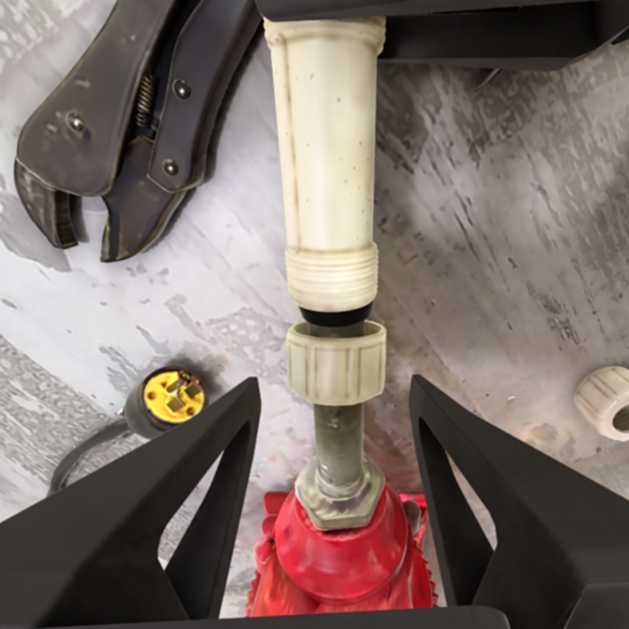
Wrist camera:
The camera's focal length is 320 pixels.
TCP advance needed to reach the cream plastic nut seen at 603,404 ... 41 millimeters.
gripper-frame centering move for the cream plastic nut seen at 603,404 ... Right: 150 millimeters; down: 54 millimeters.
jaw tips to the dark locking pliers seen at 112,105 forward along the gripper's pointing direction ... 70 millimeters.
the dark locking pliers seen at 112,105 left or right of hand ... Left.
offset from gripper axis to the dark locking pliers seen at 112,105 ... Left: 88 millimeters; up: 91 millimeters.
